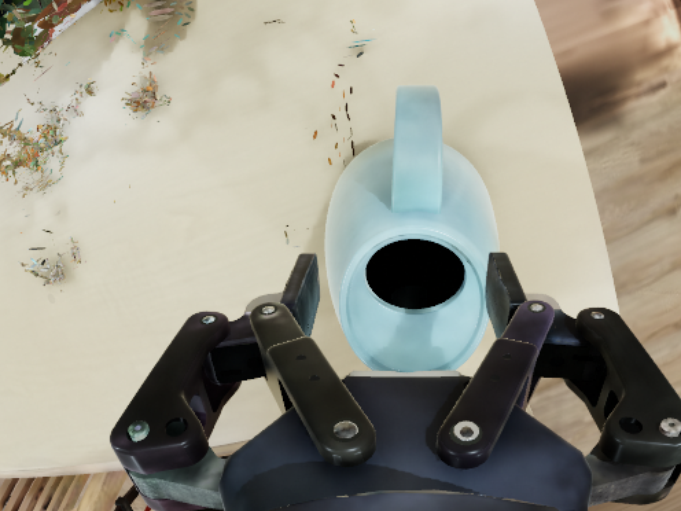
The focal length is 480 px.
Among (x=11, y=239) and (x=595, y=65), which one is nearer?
(x=11, y=239)

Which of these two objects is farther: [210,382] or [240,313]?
[240,313]

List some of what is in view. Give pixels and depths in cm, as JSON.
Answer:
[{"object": "blue watering can", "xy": [391, 258], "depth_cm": 41.0}]

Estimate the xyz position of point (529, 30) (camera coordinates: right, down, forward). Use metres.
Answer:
(0.151, -0.182, 0.337)

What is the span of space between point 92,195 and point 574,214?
0.46 meters

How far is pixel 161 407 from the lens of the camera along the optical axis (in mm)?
111

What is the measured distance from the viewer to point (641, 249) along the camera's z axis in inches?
43.48

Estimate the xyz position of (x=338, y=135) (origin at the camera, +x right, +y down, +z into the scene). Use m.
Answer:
(-0.003, -0.098, 0.386)

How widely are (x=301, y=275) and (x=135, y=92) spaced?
31.1cm

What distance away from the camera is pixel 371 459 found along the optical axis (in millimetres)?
97

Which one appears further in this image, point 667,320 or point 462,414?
point 667,320

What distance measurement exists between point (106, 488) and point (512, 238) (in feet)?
2.02

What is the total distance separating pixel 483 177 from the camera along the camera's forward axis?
383 millimetres

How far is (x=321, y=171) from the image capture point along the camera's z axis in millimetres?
398

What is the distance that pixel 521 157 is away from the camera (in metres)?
0.37

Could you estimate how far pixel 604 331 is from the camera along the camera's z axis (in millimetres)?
121

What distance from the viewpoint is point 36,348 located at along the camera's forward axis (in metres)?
0.51
